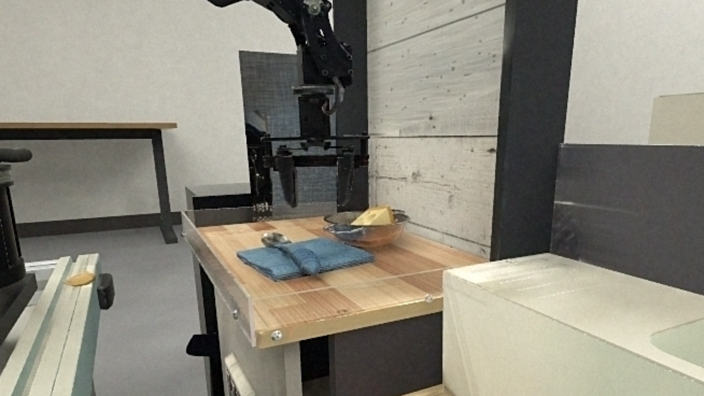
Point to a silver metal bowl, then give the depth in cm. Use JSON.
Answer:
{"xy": [353, 231], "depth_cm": 46.6}

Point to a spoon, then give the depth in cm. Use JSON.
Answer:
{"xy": [301, 254], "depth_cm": 40.7}

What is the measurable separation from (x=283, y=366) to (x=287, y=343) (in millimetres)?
17

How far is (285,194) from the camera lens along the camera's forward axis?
1.465ft

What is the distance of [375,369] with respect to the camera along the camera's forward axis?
33.4 cm

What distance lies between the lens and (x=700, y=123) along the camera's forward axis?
0.766 m

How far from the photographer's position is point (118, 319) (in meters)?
1.693

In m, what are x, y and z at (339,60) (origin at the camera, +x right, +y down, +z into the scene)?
(-0.008, -0.114, 0.427)

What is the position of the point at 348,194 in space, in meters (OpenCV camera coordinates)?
(-0.001, 0.001, 0.449)

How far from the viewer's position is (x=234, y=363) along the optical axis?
1.606 feet

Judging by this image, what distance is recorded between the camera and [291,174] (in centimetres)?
44.3

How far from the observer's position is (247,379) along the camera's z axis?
1.477ft

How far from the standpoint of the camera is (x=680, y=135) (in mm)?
795
